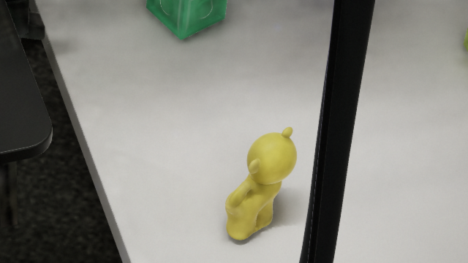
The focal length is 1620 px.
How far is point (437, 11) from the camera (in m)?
1.57
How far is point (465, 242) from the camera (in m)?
1.38
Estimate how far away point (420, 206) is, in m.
1.40
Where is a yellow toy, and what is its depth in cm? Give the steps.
Location: (251, 215)
Edges: (236, 239), (283, 130)
Span in pixels = sqrt((283 - 236)^2 + (239 - 130)^2) = 119 px
True span: about 9.9 cm
Distance from the camera = focal length * true span / span in pixels = 1620 * 9.9 / 119 = 134.8 cm
